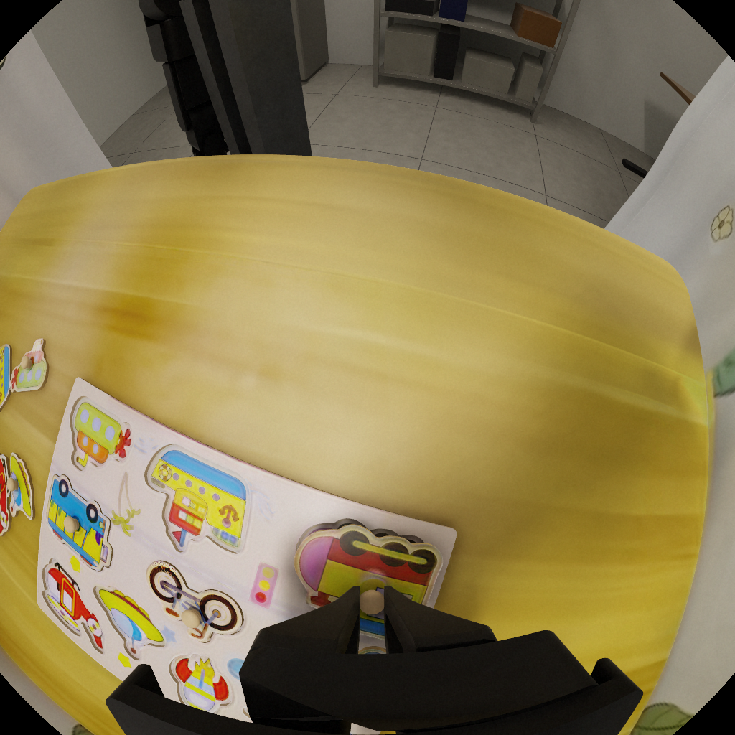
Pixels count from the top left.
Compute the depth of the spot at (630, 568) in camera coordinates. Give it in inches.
5.7 in.
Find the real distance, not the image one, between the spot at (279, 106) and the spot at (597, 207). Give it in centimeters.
162.2 cm.
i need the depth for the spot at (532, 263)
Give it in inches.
8.5 in.
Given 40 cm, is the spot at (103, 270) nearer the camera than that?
Yes.
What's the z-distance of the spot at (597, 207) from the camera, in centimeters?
122.7 cm.
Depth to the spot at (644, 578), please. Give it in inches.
5.6 in.
